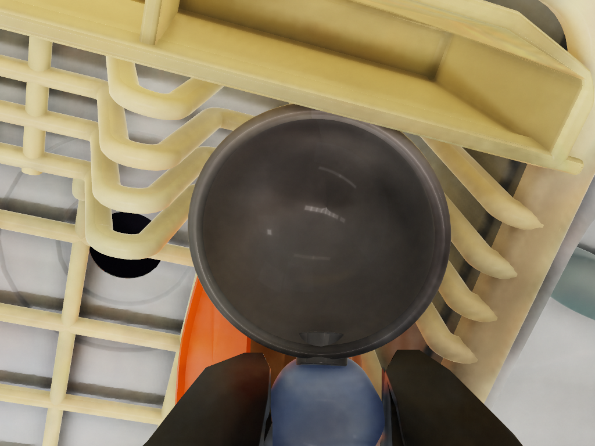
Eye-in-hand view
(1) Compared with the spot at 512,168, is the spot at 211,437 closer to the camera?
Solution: Yes.
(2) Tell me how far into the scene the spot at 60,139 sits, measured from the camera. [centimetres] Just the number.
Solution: 14.8
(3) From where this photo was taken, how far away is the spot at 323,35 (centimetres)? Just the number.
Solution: 12.2
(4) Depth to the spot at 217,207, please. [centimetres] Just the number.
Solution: 10.2
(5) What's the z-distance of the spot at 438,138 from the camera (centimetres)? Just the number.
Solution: 8.9
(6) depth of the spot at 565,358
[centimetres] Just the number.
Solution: 19.9
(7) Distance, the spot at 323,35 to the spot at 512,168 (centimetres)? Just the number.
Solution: 4.2
